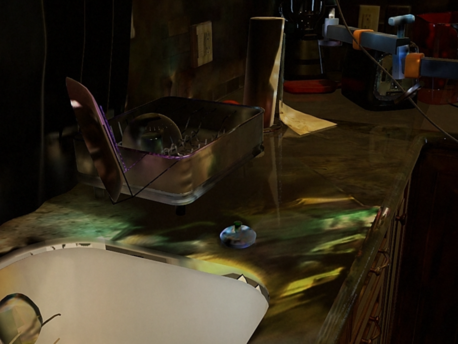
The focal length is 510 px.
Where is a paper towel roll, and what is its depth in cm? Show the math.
Location: (266, 80)
Edges: (245, 70), (279, 73)
Apparent size = √((279 − 245)² + (73 − 70)²) = 34 px
Real size ≈ 8.6 cm
Distance = focal length × real size / apparent size = 510 × 8.6 / 34 = 129.0 cm
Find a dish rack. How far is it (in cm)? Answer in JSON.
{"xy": [182, 187], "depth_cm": 86.1}
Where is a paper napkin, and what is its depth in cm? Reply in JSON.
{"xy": [297, 121], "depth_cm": 140.3}
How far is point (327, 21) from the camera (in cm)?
83.7
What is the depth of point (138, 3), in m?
1.18
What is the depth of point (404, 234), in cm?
147.2
